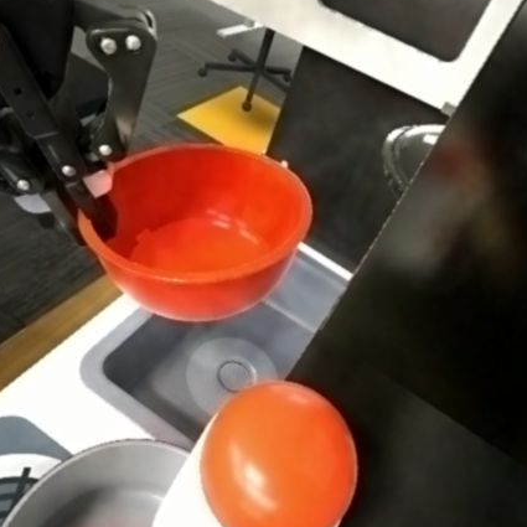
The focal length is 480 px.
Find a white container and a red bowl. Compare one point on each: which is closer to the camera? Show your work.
White container: pixel (287, 494), depth ~ 7.4 cm
Red bowl: pixel (215, 262), depth ~ 28.7 cm
Comparison: 7.4 < 28.7
Closer: white container
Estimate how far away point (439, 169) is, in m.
0.127
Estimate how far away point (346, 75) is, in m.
0.429
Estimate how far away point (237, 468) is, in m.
0.076
